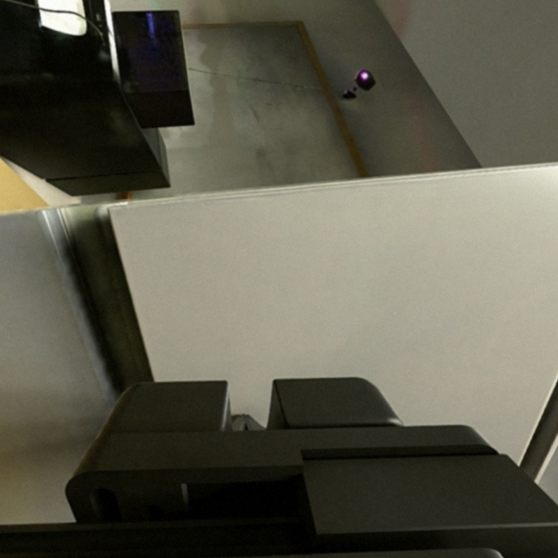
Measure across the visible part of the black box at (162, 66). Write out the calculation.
Real size ~ 14.6 cm
Edge pixels: (120, 72), (187, 64)
Apparent size = sqrt((187 - 120)**2 + (72 - 64)**2) = 67 px
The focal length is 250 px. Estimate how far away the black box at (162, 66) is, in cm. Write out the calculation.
Depth = focal length * real size / apparent size = 250 * 14.6 / 67 = 54.5 cm
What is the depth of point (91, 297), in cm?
14.4
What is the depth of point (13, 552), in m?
0.030
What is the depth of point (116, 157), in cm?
77.3
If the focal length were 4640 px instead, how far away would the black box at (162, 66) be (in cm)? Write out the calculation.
Depth = focal length * real size / apparent size = 4640 * 14.6 / 67 = 1011.1 cm
